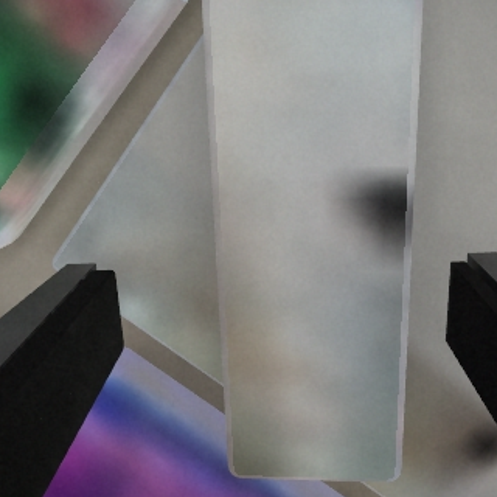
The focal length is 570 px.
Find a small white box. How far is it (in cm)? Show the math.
Position in the image: (284, 205)
Endpoints: (212, 199), (413, 199)
Span in pixels = 413 − 212 = 201 px
Physical span ≈ 3.5 cm
Distance = focal length × physical span / span in pixels = 570 × 3.5 / 201 = 9.9 cm
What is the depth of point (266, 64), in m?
0.10
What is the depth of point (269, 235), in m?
0.10
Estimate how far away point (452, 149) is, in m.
0.11
